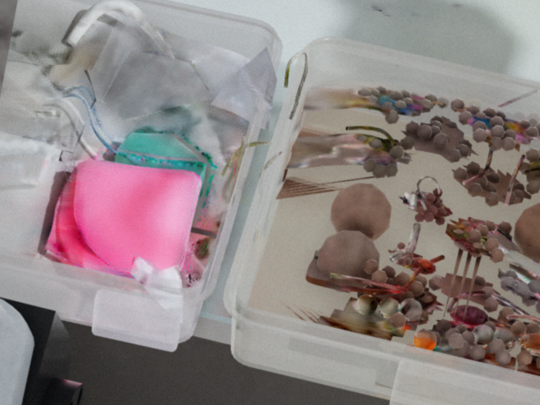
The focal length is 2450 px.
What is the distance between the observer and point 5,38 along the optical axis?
1.569 ft

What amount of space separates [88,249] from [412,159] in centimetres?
13.9

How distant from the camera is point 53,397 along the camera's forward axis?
27.92 inches

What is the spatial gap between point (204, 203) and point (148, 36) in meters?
0.086

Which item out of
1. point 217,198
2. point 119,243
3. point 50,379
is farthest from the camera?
point 217,198

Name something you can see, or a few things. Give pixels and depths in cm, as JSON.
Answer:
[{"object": "clear box", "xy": [97, 305], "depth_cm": 88.5}]

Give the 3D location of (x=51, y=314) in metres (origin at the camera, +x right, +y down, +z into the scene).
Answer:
(-0.062, 0.032, 0.694)

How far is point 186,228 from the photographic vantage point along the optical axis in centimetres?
91.0

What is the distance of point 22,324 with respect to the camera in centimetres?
67.5

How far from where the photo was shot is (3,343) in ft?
2.175

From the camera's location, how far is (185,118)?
3.235ft

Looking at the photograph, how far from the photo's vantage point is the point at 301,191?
0.970 meters

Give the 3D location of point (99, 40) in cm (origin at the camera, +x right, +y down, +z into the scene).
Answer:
(-6.9, -6.6, 99.3)

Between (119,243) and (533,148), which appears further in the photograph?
(533,148)

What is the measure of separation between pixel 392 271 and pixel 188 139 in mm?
107

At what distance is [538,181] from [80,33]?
193 mm

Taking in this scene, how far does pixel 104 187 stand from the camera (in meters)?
0.917
